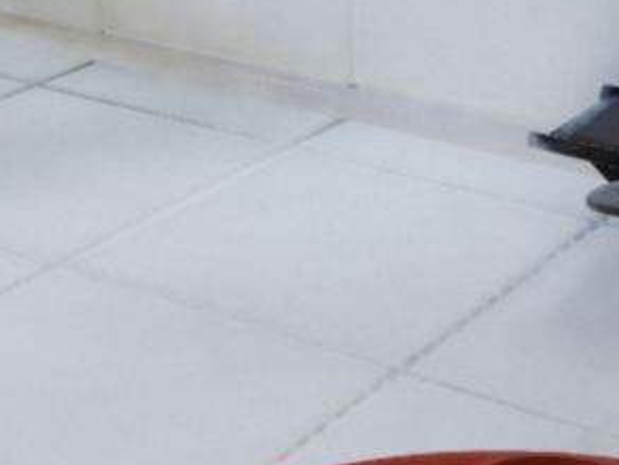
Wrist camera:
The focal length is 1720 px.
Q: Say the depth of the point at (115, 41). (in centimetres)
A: 64.6 centimetres
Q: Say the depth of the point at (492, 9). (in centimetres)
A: 54.7 centimetres
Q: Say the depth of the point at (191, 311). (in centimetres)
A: 45.1 centimetres
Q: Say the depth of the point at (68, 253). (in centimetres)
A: 48.5 centimetres
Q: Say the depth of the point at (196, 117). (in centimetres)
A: 58.6 centimetres
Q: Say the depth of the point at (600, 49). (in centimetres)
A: 52.9 centimetres
